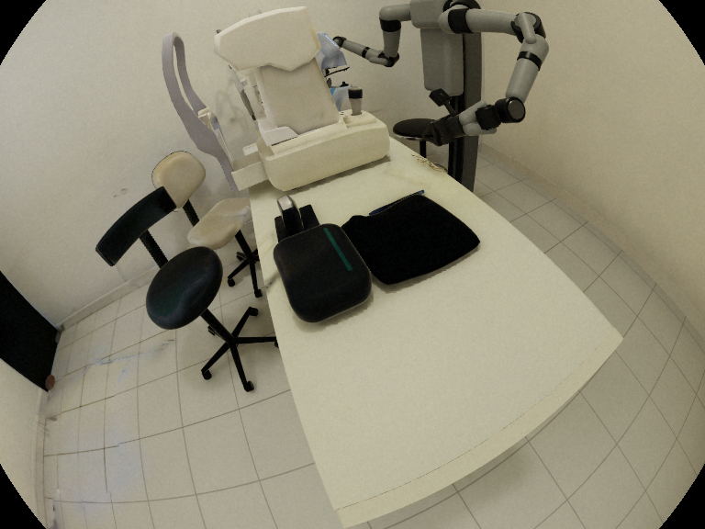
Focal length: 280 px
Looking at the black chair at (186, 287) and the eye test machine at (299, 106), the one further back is the black chair.
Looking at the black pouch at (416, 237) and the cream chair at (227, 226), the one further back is the cream chair.
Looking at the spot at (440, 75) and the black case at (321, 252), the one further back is the spot at (440, 75).
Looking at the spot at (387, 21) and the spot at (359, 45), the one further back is the spot at (359, 45).
